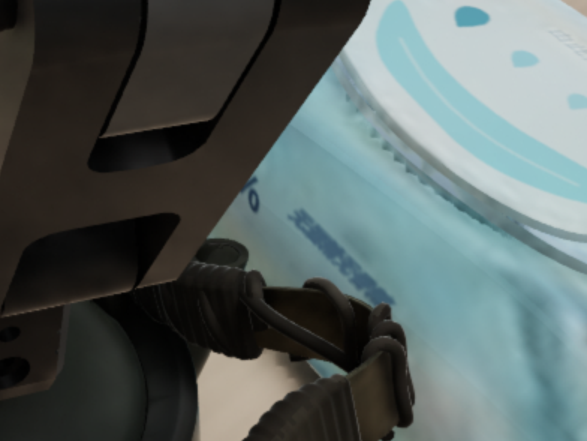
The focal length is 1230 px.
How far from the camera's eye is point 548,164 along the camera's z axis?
27.2 cm

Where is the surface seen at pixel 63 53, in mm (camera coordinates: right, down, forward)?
(-14, -11, 77)

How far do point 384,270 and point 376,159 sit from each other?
0.024 metres

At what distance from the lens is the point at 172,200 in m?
0.107

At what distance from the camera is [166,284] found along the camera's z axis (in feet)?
0.667

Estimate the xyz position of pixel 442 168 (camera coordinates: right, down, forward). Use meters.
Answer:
(0.031, -0.011, 0.267)

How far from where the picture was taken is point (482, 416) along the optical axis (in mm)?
255

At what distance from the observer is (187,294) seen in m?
0.200

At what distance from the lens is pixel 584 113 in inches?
11.33

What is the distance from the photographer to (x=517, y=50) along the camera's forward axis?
0.988 ft

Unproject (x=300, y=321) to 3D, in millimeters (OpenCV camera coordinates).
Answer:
(1, 16, 193)

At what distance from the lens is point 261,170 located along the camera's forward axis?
292mm

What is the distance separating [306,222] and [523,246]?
49 millimetres

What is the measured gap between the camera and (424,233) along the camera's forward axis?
0.267 m
